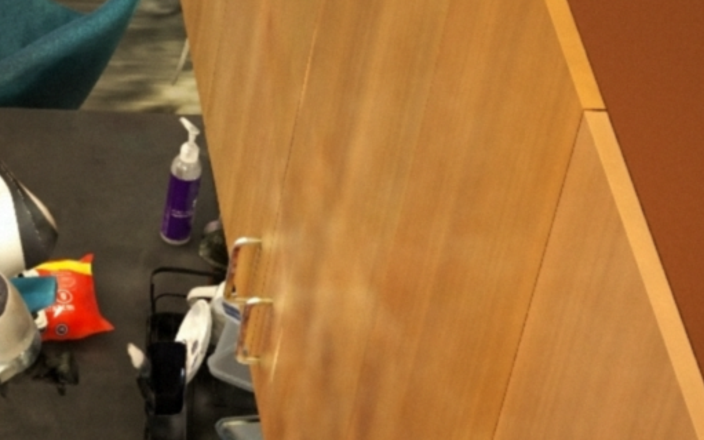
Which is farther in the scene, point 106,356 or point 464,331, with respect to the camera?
point 106,356

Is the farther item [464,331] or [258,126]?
[258,126]

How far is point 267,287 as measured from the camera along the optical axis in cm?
351.8

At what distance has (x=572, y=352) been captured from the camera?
2341 mm

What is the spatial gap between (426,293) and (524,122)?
0.345m

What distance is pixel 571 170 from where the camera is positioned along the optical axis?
2357mm

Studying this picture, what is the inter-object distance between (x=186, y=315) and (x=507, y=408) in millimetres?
1820

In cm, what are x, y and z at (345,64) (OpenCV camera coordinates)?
(-0.7, -16.7, 315.1)

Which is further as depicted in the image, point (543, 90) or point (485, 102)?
point (485, 102)

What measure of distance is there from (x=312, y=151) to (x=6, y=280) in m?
0.618

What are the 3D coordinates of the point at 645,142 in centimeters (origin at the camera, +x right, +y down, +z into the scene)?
(23.0, -6.1, 231.0)

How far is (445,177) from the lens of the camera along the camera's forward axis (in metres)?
2.733

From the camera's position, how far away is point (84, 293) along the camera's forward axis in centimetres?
436.3

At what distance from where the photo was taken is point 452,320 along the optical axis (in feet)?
8.845

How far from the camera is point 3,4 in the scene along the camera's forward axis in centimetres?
559.7

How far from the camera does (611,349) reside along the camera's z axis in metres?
2.247

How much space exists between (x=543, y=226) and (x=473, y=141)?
235 millimetres
